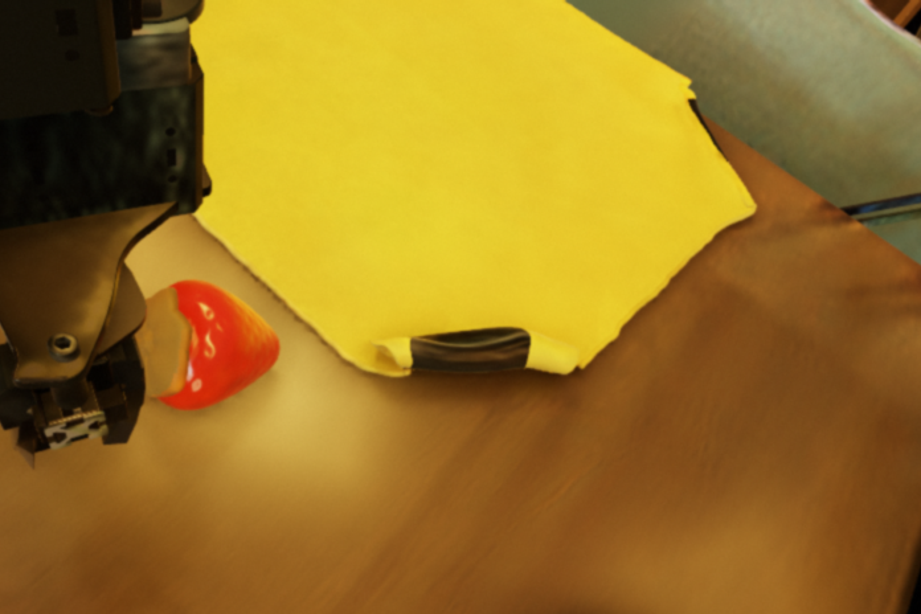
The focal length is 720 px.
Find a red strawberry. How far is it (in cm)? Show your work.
Location: (193, 363)
Endpoints: (171, 284), (228, 398)
Size in pixels = √((228 − 171)² + (398 − 284)²) = 127 px
Real size ≈ 4.0 cm
Distance from the camera = focal length × real size / size in pixels = 720 × 4.0 / 127 = 22.7 cm
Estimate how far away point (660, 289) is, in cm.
32.8
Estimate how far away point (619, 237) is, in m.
0.342
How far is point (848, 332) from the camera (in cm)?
34.9
